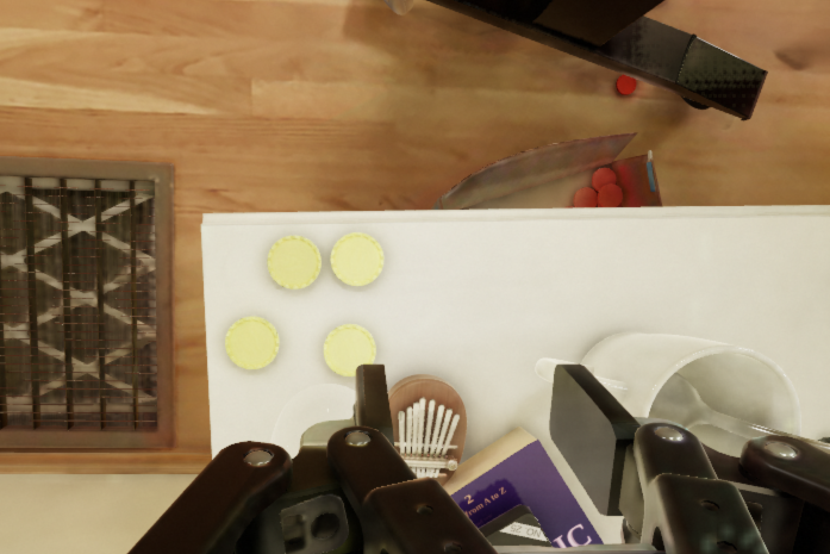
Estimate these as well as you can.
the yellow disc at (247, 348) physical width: 3.2 cm
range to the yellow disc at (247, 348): 37.1 cm
